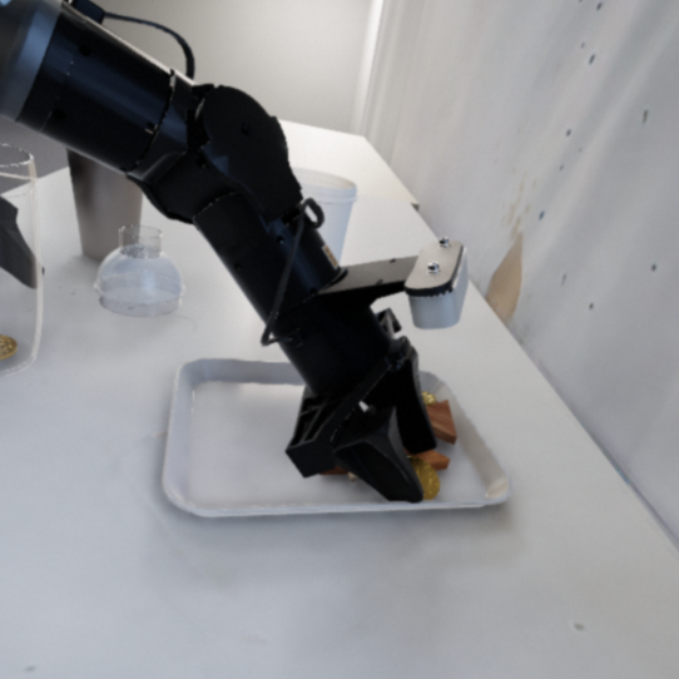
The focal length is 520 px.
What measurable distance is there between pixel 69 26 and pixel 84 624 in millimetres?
263

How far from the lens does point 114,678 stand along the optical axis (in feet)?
0.748

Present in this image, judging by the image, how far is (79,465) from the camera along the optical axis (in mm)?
336

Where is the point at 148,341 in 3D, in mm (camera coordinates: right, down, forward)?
(-174, 2, 488)

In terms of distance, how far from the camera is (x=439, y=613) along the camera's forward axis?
0.281 metres

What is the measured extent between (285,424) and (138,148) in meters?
0.224

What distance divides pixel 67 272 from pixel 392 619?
506 mm

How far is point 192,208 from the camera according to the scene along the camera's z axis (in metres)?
0.292

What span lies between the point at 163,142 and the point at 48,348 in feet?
0.890

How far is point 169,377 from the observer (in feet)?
1.448

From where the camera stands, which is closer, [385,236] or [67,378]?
[67,378]

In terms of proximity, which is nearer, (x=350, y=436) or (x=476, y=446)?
(x=350, y=436)

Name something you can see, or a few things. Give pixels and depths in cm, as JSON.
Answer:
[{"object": "clear dome", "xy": [123, 278], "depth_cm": 51.0}]

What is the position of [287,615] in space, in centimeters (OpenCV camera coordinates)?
(-2.6, 14.1, 26.6)

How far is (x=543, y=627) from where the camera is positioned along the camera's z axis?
0.284m

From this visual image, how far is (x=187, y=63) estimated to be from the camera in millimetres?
285

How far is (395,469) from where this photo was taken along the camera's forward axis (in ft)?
1.042

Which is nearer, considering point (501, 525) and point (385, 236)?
point (501, 525)
